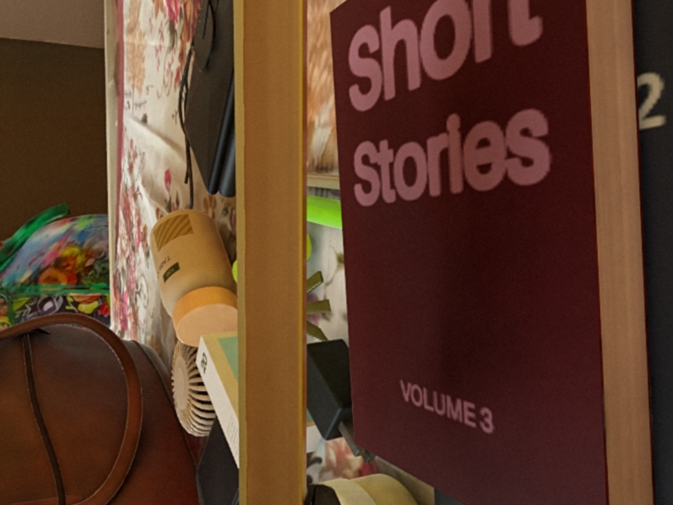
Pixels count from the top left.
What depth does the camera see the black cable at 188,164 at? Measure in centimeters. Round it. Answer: 52 cm.
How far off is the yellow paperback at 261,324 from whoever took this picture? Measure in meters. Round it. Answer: 0.07 m.
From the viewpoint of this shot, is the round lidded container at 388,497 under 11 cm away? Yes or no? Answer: No.
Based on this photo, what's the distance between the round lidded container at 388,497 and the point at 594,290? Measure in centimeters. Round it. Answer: 16 cm.
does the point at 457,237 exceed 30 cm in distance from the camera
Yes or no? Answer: No.
